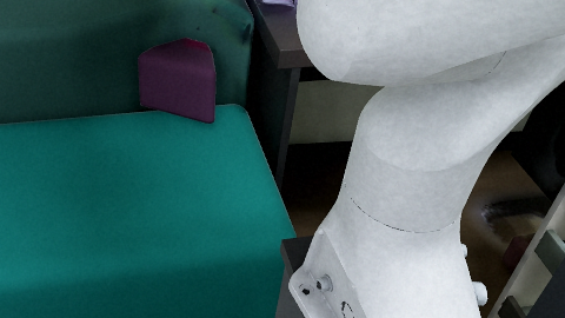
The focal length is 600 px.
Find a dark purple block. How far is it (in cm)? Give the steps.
Location: (186, 73)
Endpoints: (176, 40), (176, 115)
Span in pixels = 115 − 40 = 75 px
Actual span ≈ 15.5 cm
Depth = focal length × actual span / span in pixels = 600 × 15.5 / 75 = 124.0 cm
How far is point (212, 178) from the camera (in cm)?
106.0
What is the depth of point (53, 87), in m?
1.155
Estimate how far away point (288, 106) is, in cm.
112.3
